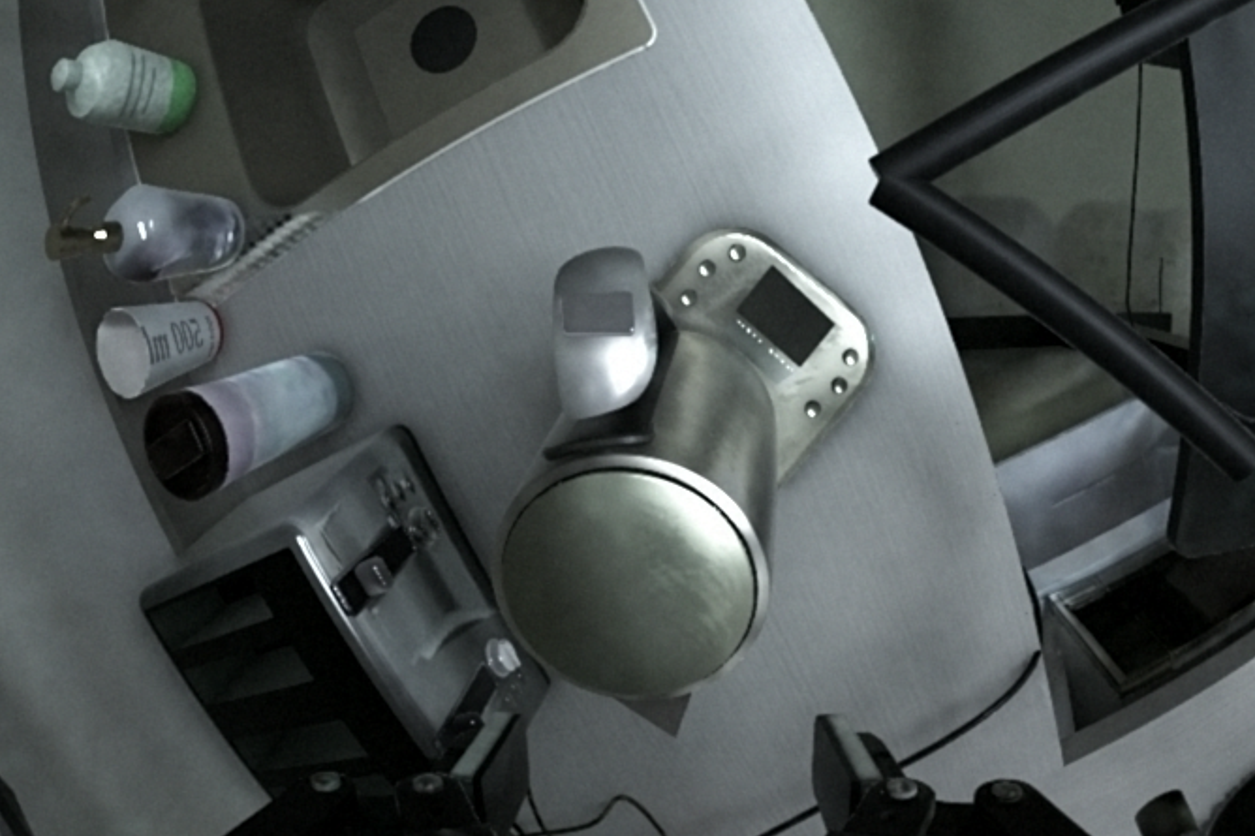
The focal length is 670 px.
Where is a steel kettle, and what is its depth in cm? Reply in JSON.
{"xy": [656, 478], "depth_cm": 24.6}
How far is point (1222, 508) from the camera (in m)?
0.47
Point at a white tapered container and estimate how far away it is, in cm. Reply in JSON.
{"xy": [141, 350], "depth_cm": 45.5}
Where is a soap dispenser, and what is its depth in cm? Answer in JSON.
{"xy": [207, 239], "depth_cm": 43.6}
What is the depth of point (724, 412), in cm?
32.4
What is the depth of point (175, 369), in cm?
44.5
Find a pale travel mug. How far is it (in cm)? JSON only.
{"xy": [254, 418], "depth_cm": 37.7}
